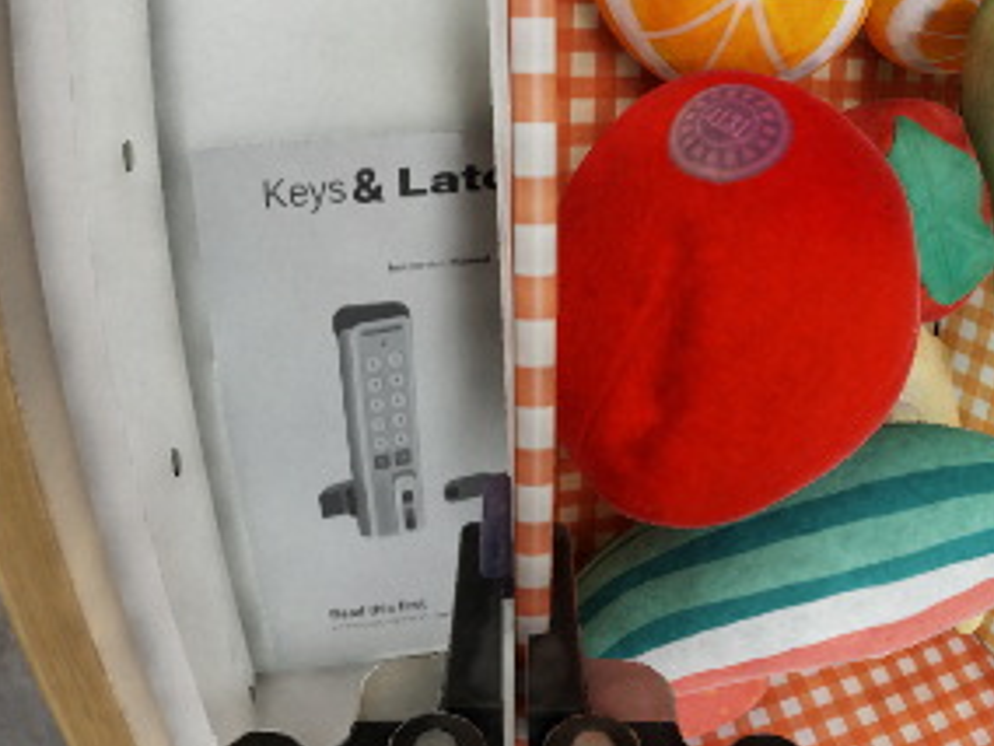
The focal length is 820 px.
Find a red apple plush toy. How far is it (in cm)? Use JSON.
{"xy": [750, 218], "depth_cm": 11.5}
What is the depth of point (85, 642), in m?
0.152
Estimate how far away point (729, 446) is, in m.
0.114
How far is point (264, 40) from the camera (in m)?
0.240
